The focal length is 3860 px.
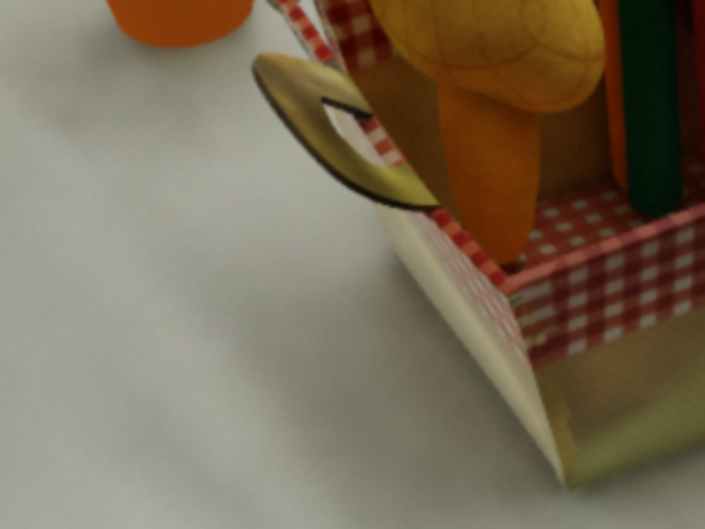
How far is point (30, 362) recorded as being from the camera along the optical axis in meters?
1.248

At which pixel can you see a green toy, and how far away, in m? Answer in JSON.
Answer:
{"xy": [646, 105], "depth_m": 1.242}

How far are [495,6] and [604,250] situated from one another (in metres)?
0.094

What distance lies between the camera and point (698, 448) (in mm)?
1183

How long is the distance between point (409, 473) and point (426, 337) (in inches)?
2.66

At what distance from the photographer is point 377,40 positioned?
1.246 m

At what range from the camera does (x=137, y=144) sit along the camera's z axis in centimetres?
134.0

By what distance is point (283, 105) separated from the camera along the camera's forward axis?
3.736 ft

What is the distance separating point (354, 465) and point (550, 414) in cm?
7.9

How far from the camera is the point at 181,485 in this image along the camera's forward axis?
1.191m

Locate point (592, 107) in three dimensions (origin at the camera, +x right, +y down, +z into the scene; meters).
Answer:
(0.079, -0.052, 1.278)

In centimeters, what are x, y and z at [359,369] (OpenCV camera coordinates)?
(0.2, 3.4, 122.9)

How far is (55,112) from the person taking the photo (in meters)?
1.360

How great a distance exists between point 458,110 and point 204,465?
136 mm

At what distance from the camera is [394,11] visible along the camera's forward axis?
117.2 centimetres
